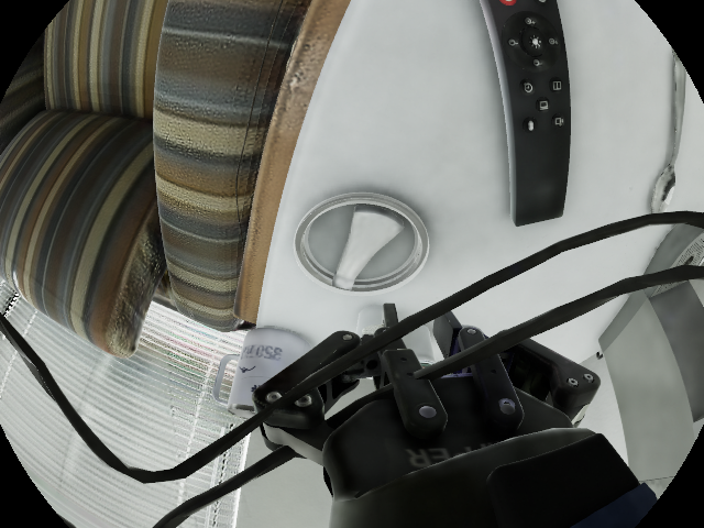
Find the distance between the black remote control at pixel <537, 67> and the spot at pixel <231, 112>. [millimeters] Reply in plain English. The distance from the black remote control at pixel <537, 67> to the spot at pixel <231, 112> is 204 millimeters.
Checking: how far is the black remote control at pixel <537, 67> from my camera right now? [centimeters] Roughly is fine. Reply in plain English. Measured from the camera, the black remote control at pixel <537, 67> is 8 centimeters away.
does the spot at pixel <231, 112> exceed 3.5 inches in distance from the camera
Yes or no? yes
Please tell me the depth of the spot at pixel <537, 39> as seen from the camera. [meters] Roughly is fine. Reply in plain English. Relative to the camera, the spot at pixel <537, 39> sits at a depth of 0.07 meters.
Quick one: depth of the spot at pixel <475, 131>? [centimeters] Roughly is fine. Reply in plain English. Relative to the camera, the spot at pixel <475, 131> sits at a depth of 12 centimeters.
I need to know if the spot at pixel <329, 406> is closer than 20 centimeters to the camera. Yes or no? yes
